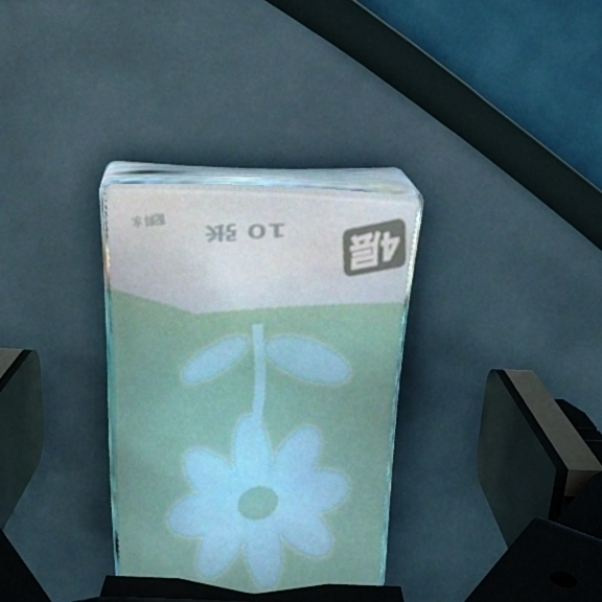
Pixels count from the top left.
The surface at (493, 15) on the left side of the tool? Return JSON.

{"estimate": false}

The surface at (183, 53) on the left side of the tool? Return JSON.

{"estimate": true}

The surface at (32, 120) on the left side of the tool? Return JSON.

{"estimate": true}

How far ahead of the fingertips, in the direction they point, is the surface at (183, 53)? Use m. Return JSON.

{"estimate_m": 0.015}

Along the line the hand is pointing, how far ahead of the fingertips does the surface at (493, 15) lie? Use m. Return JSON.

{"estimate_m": 0.021}

